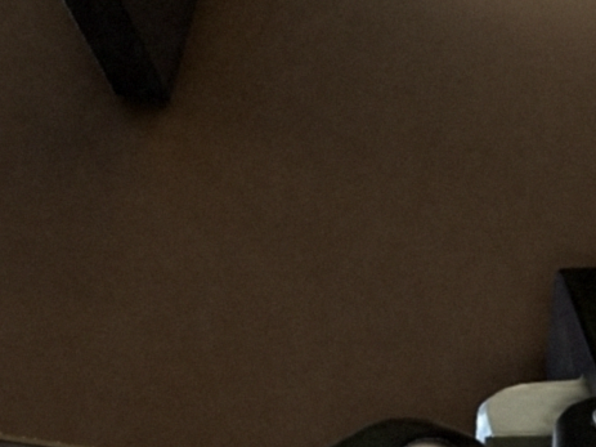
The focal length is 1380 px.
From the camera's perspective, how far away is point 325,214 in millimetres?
187

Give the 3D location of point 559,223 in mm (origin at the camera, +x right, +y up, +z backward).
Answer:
(35, 0, -181)

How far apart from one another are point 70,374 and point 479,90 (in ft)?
0.22

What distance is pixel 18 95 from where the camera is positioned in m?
0.20

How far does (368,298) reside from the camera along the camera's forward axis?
18.1 centimetres

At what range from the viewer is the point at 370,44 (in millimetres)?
197

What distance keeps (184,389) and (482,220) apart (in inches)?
1.76

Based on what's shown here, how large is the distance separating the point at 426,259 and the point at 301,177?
0.02 m

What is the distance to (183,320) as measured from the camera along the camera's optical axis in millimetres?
183

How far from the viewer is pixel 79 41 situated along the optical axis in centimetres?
20.5

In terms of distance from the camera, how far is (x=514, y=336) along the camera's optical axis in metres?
0.17

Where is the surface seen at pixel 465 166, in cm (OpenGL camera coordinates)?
(2.3, 0.8, -18.7)

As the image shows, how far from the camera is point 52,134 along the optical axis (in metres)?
0.20

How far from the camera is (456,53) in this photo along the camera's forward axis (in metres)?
0.20

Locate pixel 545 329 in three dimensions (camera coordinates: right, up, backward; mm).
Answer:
(32, -14, -175)
